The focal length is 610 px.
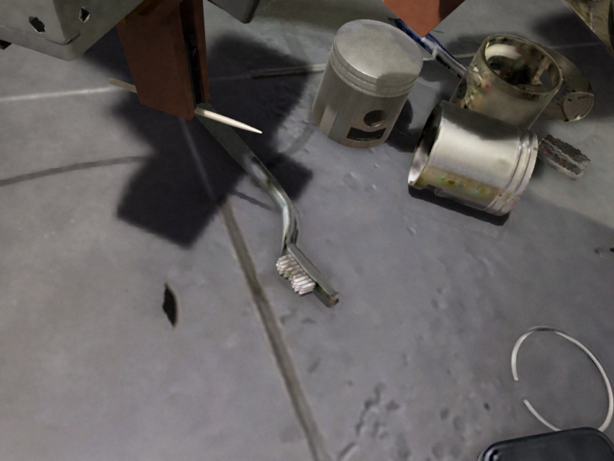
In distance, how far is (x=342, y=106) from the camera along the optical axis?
15.07 inches

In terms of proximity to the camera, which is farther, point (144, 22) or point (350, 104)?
point (350, 104)

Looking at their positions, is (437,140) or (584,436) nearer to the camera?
(584,436)

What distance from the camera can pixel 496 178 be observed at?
0.360 metres

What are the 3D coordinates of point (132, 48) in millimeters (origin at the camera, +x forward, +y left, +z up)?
(250, 72, 75)

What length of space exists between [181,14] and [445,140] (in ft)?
0.573

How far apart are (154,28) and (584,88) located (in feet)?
1.315

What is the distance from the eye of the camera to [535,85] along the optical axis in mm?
414

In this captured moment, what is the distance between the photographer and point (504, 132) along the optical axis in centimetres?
36.2

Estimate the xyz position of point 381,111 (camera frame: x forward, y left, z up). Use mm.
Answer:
(394, -48, 77)

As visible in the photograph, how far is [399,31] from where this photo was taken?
38.7 cm

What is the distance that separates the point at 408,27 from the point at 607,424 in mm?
322

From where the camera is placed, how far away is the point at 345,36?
0.371 meters

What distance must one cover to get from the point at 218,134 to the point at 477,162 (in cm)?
15.8

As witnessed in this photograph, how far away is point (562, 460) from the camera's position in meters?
0.300

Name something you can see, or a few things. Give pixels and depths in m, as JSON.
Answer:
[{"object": "toothbrush", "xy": [552, 150], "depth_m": 0.432}, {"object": "silver piston ring", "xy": [609, 418], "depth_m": 0.332}, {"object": "thin rod", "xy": [213, 114], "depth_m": 0.276}]

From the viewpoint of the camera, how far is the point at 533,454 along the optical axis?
0.980 feet

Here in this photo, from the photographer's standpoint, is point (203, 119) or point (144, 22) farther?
point (203, 119)
